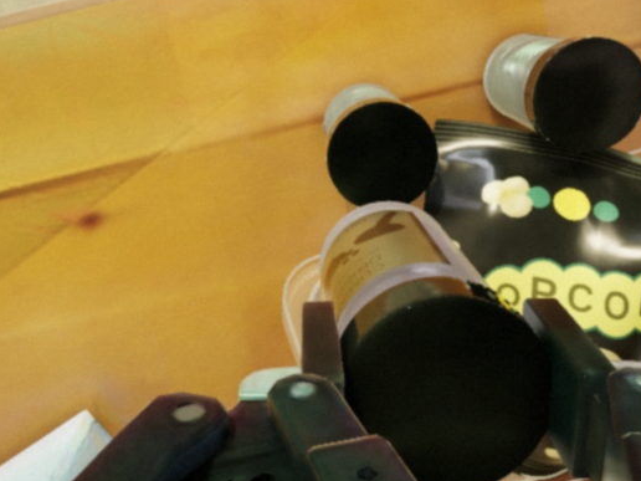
What's the camera's distance to pixel [13, 37]?
I'd say 36.8 cm.
What's the camera's distance to pixel [640, 195]?
I'd say 31.2 cm.
What's the camera's distance to pixel [144, 445]?
I'd say 11.0 cm.
What's the camera's distance to pixel [431, 364]?
I'd say 14.9 cm.
